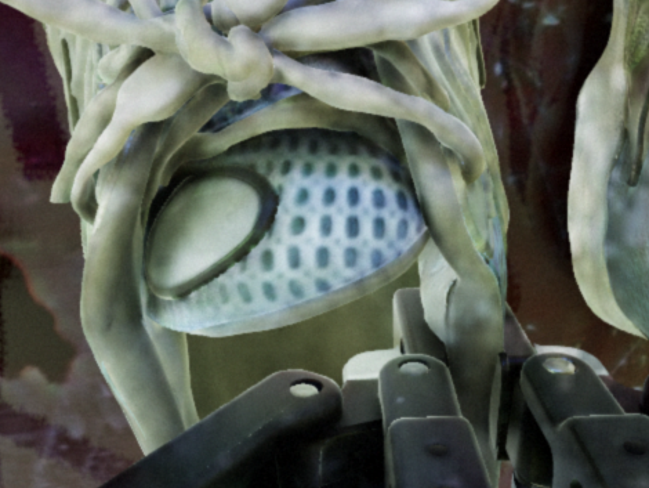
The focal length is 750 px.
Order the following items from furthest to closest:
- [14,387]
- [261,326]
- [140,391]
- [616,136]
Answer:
[14,387] → [616,136] → [140,391] → [261,326]

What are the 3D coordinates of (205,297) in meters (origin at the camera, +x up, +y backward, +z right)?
(-0.008, -0.108, -0.017)

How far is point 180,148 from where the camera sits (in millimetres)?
115

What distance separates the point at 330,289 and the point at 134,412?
6.5 cm

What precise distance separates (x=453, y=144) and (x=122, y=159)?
4.7 centimetres

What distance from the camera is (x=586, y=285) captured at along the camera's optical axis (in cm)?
25.8

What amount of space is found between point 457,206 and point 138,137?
0.047m

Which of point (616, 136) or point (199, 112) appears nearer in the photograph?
point (199, 112)

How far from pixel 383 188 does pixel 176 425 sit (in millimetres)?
77

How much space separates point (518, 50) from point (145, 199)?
188 mm

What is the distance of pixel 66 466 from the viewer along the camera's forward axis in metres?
0.313

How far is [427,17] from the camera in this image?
9.7 cm

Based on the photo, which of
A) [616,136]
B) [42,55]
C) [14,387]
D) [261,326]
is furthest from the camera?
[14,387]

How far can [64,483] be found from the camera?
0.315m

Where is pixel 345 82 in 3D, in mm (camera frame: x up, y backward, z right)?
(21, -98, 3)

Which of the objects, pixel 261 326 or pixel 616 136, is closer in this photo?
pixel 261 326

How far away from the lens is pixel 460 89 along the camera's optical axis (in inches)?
4.61

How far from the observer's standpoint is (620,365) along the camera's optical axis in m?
0.303

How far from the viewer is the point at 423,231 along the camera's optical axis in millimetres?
106

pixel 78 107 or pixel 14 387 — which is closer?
pixel 78 107

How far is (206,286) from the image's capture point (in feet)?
0.352

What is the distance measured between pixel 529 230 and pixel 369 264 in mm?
198

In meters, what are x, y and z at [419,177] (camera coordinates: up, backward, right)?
(0.009, -0.103, 0.013)
